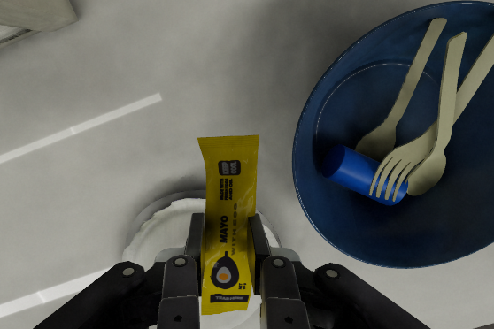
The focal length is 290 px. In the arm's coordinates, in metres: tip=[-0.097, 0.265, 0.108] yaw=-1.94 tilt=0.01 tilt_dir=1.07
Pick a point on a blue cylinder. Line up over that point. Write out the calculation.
Blue cylinder: at (346, 168)
Where the gripper would land: (224, 161)
Offset right in the picture ≈ 0.094 m
Offset up in the picture ≈ 0.006 m (measured parallel to the ground, though from here the point appears below the landing spot)
Picture right, in the arm's axes = (cos(yaw), sin(yaw)) = (cos(-1.94), sin(-1.94)) = (-0.361, -0.933)
Picture up, in the arm's axes = (-sin(yaw), cos(yaw)) = (0.933, -0.361)
Move = offset right · picture right + offset up · picture up = 0.094 · (-0.361, -0.933) + 0.006 · (0.933, -0.361) = (-0.028, -0.090) m
Target = tip + move = (-0.097, 0.265) + (-0.028, -0.090) = (-0.125, 0.175) m
Distance to move = √((-0.028)² + (-0.090)²) = 0.094 m
Lined up to begin with (within 0.02 m)? 0.094 ≥ 0.02, so no
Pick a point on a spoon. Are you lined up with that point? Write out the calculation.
Spoon: at (454, 49)
Where the gripper would land: (224, 161)
Offset right in the picture ≈ 0.119 m
Offset up in the picture ≈ 0.091 m
Picture right, in the arm's axes = (cos(yaw), sin(yaw)) = (cos(-1.94), sin(-1.94)) = (-0.361, -0.933)
Picture up, in the arm's axes = (-sin(yaw), cos(yaw)) = (0.933, -0.361)
Move = offset right · picture right + offset up · picture up = 0.119 · (-0.361, -0.933) + 0.091 · (0.933, -0.361) = (0.042, -0.144) m
Target = tip + move = (-0.097, 0.265) + (0.042, -0.144) = (-0.055, 0.121) m
Distance to move = √(0.042² + (-0.144)²) = 0.150 m
Lined up (within 0.02 m)? 0.150 ≥ 0.02, so no
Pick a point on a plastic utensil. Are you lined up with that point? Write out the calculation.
Plastic utensil: at (374, 147)
Where the gripper would land: (224, 161)
Offset right in the picture ≈ 0.128 m
Offset up in the picture ≈ 0.015 m
Picture right, in the arm's axes = (cos(yaw), sin(yaw)) = (cos(-1.94), sin(-1.94)) = (-0.361, -0.933)
Picture up, in the arm's axes = (-sin(yaw), cos(yaw)) = (0.933, -0.361)
Move = offset right · picture right + offset up · picture up = 0.128 · (-0.361, -0.933) + 0.015 · (0.933, -0.361) = (-0.032, -0.125) m
Target = tip + move = (-0.097, 0.265) + (-0.032, -0.125) = (-0.129, 0.140) m
Distance to move = √((-0.032)² + (-0.125)²) = 0.129 m
Lined up (within 0.02 m)? 0.129 ≥ 0.02, so no
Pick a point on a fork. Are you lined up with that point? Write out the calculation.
Fork: at (406, 156)
Where the gripper would land: (224, 161)
Offset right in the picture ≈ 0.133 m
Offset up in the picture ≈ 0.018 m
Picture right, in the arm's axes = (cos(yaw), sin(yaw)) = (cos(-1.94), sin(-1.94)) = (-0.361, -0.933)
Picture up, in the arm's axes = (-sin(yaw), cos(yaw)) = (0.933, -0.361)
Move = offset right · picture right + offset up · picture up = 0.133 · (-0.361, -0.933) + 0.018 · (0.933, -0.361) = (-0.031, -0.131) m
Target = tip + move = (-0.097, 0.265) + (-0.031, -0.131) = (-0.128, 0.134) m
Distance to move = √((-0.031)² + (-0.131)²) = 0.135 m
Lined up (within 0.02 m)? 0.135 ≥ 0.02, so no
